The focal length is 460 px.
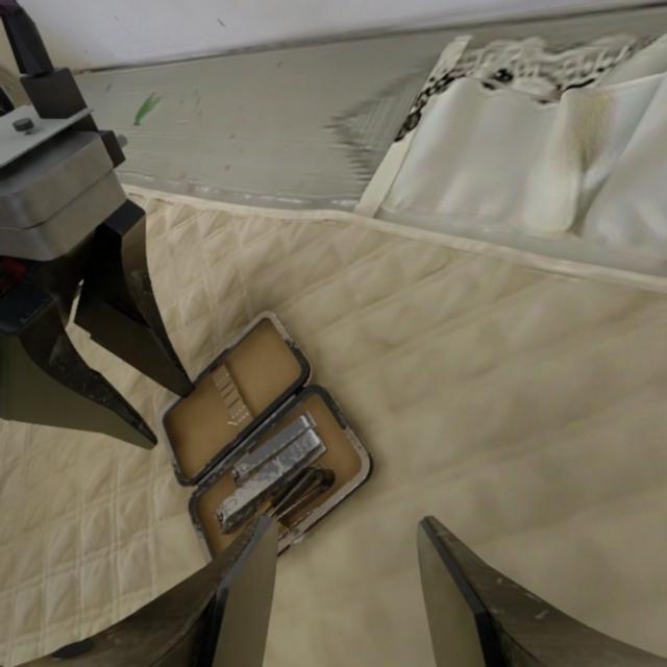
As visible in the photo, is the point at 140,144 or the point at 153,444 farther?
the point at 140,144

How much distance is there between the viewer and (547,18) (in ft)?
0.913

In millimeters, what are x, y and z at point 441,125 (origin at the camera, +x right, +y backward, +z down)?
(67, -282, -128)

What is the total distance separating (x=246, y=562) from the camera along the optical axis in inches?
3.80

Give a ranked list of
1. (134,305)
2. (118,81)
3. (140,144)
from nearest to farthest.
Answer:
1. (134,305)
2. (140,144)
3. (118,81)

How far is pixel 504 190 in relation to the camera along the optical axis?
0.250 m

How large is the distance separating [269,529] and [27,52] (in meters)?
0.160

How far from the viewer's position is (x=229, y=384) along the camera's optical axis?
0.914 ft

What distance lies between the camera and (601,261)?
21.5 centimetres

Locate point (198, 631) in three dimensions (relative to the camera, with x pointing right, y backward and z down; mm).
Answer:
(-22, -76, 49)

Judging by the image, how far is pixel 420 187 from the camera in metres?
0.281

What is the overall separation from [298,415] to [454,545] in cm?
14.9

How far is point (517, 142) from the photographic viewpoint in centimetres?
25.3

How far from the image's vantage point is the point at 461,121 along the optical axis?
277mm

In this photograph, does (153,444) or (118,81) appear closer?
(153,444)

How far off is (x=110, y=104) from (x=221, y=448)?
1.612 feet
